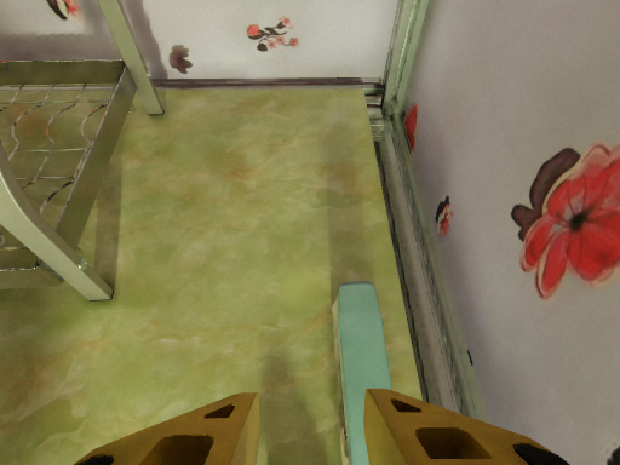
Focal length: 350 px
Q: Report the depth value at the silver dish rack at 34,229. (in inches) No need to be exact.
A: 9 inches
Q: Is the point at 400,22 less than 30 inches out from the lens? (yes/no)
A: yes
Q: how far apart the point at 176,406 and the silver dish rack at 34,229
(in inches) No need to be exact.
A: 6 inches
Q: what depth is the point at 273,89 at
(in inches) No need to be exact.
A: 20 inches
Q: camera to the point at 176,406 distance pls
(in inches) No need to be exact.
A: 11 inches
